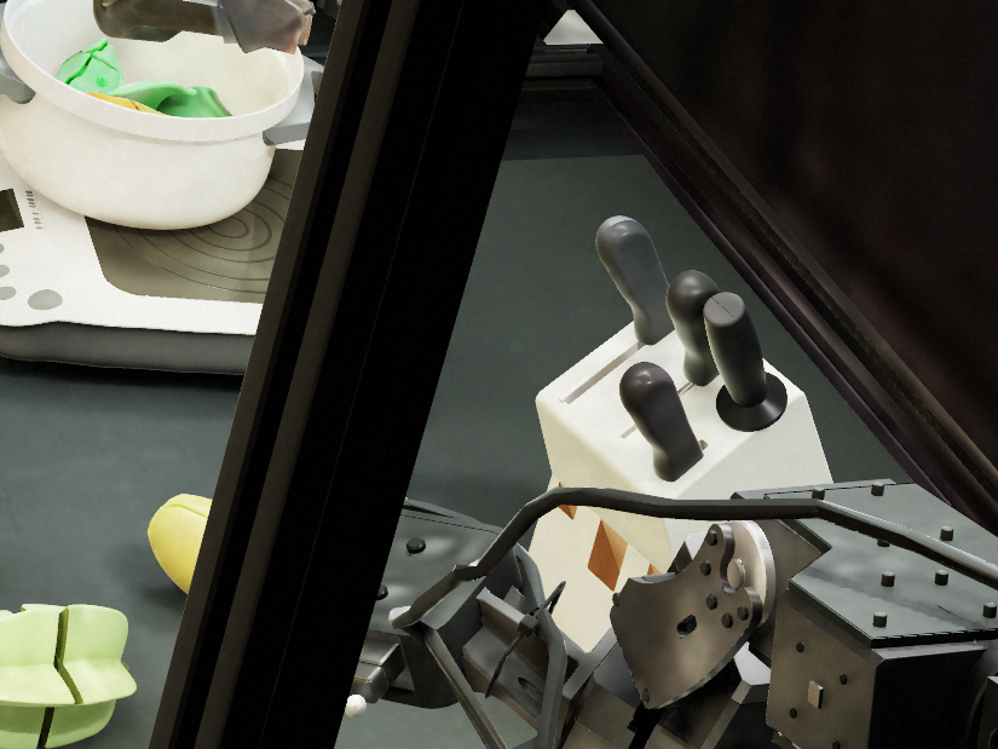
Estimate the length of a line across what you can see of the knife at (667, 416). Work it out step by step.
Physical size ≈ 1.7 cm
Edges: (638, 430), (684, 409)
Size in pixels = √((684 − 638)² + (430 − 409)²) = 51 px
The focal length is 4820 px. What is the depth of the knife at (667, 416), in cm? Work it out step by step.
Depth = focal length × physical size / size in pixels = 4820 × 1.7 / 51 = 160.7 cm
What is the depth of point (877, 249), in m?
1.922
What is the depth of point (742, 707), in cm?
118.5
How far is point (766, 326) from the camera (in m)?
1.938
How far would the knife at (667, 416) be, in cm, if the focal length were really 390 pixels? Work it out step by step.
Depth = focal length × physical size / size in pixels = 390 × 1.7 / 51 = 13.0 cm
